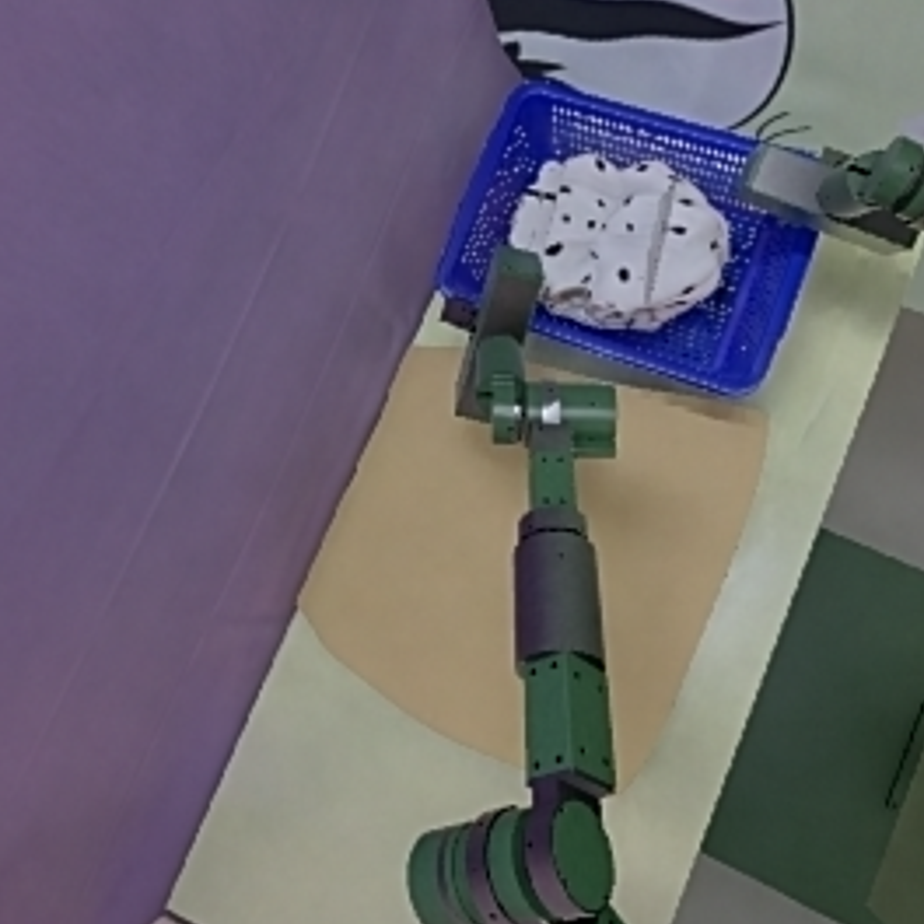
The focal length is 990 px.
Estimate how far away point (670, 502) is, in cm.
106.6
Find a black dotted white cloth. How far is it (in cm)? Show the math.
Position in the image: (589, 236)
Endpoints: (511, 231), (727, 255)
Size in the image = √((727 - 511)² + (255 - 231)²) = 217 px
Real size ≈ 22.4 cm
Distance from the camera = focal length · real size / size in the image = 990 · 22.4 / 217 = 102.2 cm
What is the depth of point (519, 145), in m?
1.102
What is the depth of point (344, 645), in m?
1.086
